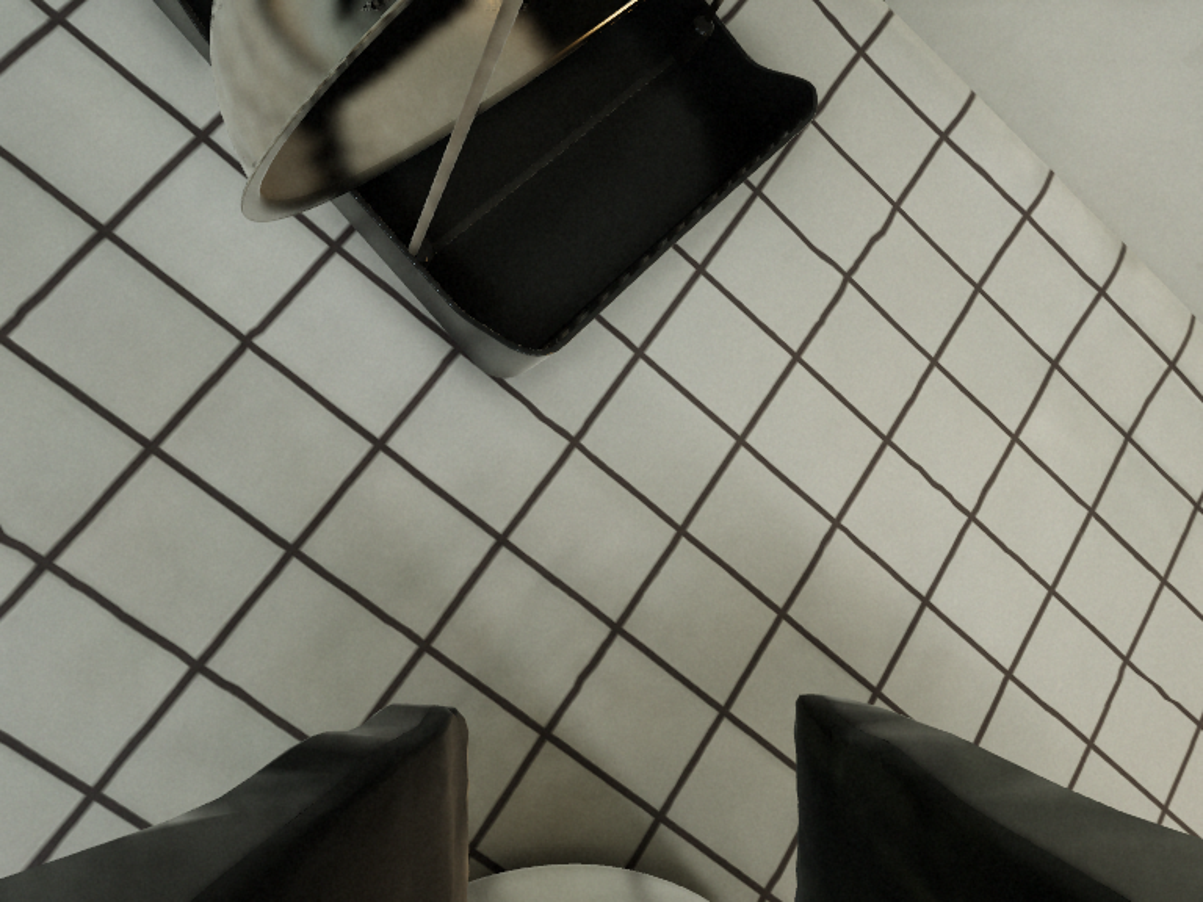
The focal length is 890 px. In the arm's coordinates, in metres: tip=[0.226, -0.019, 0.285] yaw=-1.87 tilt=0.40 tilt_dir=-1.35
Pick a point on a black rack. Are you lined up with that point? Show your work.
Black rack: pixel (603, 147)
Going straight down, the gripper lands at: (376, 624)
Gap right in the image ≈ 0.070 m
Gap up in the image ≈ 0.157 m
Image right, in the arm's axes = (cos(yaw), sin(yaw)) = (cos(-1.87), sin(-1.87)) = (-0.295, -0.956)
Image up, in the arm's axes = (-sin(yaw), cos(yaw)) = (0.956, -0.295)
Move = gap right × image right + gap up × image up = 0.070 × (-0.295, -0.956) + 0.157 × (0.956, -0.295) = (0.129, -0.113) m
Target = tip + move = (0.226, -0.019) + (0.129, -0.113) = (0.355, -0.132) m
Distance to move = √(0.129² + (-0.113)²) = 0.171 m
Lined up (within 0.02 m)? 0.171 ≥ 0.02, so no
